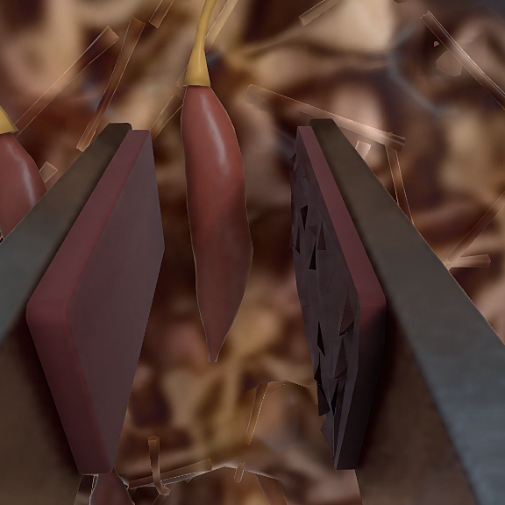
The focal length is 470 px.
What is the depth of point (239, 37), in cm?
8.6
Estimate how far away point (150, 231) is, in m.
0.069
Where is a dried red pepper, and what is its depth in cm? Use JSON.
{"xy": [225, 227], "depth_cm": 7.5}
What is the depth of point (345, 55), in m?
0.075
